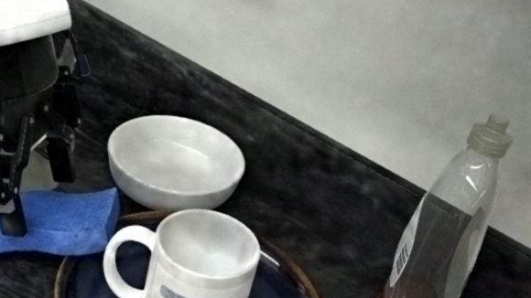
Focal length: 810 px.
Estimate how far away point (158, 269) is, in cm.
59.9
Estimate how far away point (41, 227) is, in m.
0.681
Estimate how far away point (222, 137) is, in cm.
84.1
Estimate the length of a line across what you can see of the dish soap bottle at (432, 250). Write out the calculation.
Real span ≈ 6.7 cm
Edges: (401, 237), (473, 267)
Apparent span = √((473 − 401)² + (267 − 237)²) = 78 px
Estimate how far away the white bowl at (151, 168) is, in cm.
82.2
